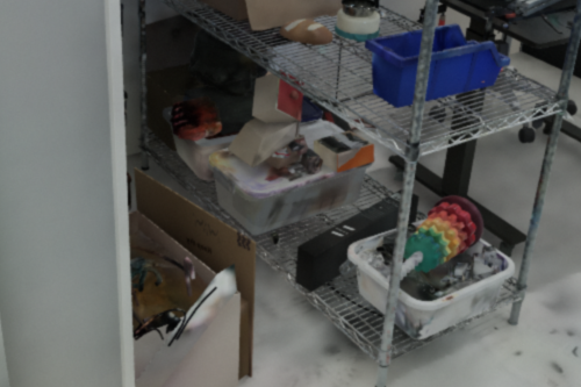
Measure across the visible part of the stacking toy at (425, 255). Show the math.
Physical size ≈ 9.8 cm
Opposite edges: (410, 237), (435, 267)
Size in pixels = √((435 − 410)² + (267 − 237)²) = 39 px
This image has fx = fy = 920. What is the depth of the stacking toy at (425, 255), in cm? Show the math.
Depth = focal length × physical size / size in pixels = 920 × 9.8 / 39 = 231.2 cm
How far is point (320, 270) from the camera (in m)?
2.475
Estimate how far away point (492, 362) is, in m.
2.483
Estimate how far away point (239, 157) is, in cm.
268.4
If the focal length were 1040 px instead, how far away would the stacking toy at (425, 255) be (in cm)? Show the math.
Depth = focal length × physical size / size in pixels = 1040 × 9.8 / 39 = 261.3 cm
